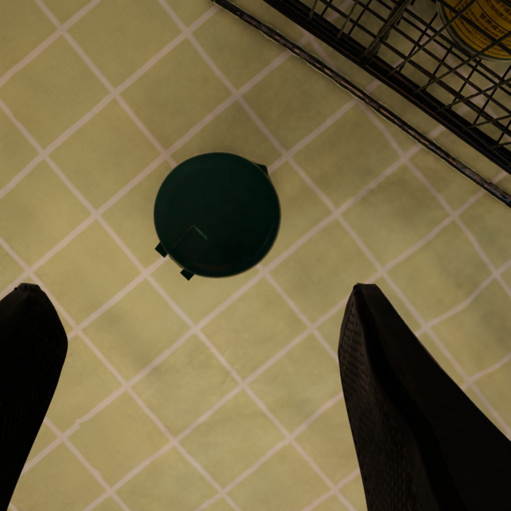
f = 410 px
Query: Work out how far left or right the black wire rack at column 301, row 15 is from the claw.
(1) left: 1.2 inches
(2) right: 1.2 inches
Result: 2
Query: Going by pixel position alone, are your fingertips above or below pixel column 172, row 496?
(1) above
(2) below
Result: 1
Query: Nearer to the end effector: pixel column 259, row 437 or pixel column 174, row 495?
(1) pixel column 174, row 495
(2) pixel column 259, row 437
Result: 2
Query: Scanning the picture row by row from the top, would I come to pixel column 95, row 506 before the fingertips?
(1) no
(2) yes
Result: 1
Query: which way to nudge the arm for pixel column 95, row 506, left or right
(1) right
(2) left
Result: 2
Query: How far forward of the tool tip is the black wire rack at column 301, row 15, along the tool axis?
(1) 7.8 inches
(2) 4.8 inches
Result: 2
